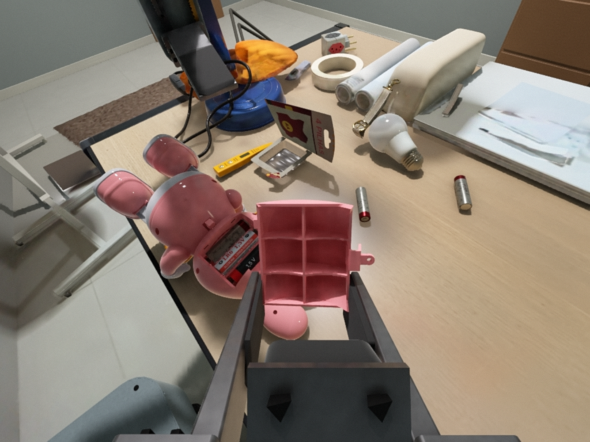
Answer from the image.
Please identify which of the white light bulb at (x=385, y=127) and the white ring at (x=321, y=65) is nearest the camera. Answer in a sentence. Pretty sure it's the white light bulb.
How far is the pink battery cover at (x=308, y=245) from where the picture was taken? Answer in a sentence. The camera is 16.0cm from the pink battery cover at (x=308, y=245).
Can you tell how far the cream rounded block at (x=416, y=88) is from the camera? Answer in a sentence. I'd say 43.2cm.
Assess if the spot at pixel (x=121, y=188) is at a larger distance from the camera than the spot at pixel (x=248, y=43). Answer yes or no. No.
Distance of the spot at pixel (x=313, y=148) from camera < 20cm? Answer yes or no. No.
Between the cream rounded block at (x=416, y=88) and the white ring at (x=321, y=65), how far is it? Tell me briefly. Looks like 23.3cm.
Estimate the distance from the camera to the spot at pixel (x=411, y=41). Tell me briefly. About 55.9cm.
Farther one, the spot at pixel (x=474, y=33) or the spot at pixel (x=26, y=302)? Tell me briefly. the spot at pixel (x=26, y=302)
